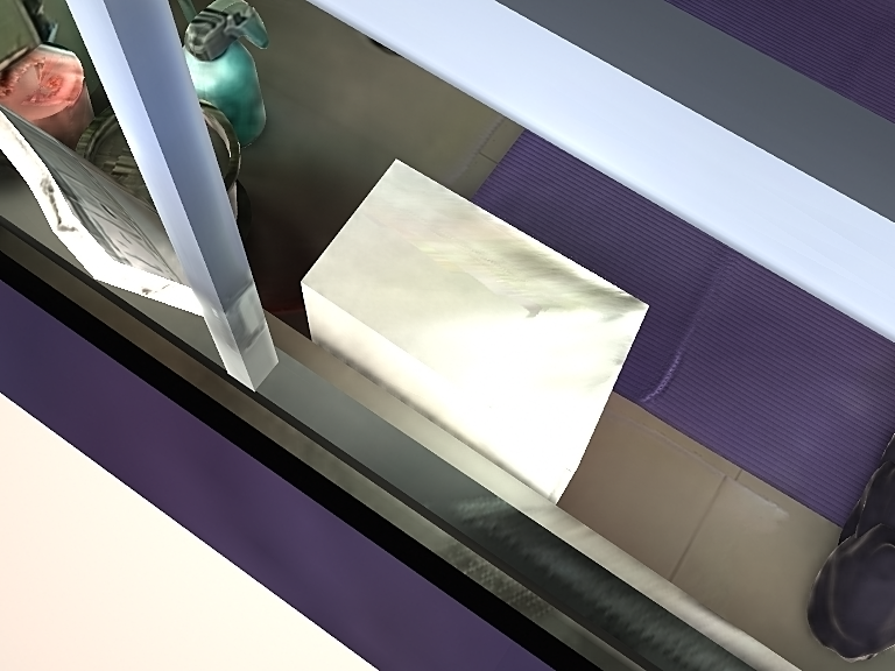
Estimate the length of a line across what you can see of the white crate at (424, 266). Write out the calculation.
True size: about 39.9 cm
Edges: (328, 246), (604, 406)
Apparent size = sqrt((604 - 328)^2 + (406 - 246)^2) = 319 px
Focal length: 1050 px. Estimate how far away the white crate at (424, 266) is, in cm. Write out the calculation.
Distance from the camera = focal length * true size / apparent size = 1050 * 39.9 / 319 = 131.3 cm
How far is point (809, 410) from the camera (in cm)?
164.7
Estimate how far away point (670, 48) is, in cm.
45.1
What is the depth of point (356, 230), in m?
1.341
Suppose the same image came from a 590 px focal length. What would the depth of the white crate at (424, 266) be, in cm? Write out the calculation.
Distance from the camera = focal length * true size / apparent size = 590 * 39.9 / 319 = 73.8 cm
